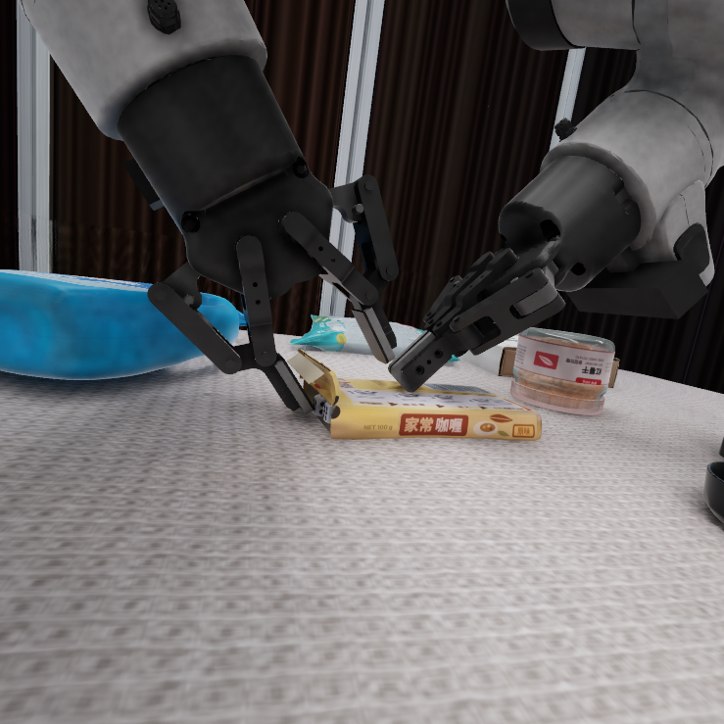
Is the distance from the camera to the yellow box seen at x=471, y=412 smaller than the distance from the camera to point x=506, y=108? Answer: Yes
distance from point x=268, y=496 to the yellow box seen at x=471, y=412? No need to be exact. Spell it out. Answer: Six inches
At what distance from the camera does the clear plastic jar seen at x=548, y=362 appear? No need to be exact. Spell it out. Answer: Fourteen inches
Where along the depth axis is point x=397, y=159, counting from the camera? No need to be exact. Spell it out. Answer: Thirty-three inches
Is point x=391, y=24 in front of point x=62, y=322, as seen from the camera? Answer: No
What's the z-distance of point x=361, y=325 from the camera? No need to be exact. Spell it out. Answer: Ten inches
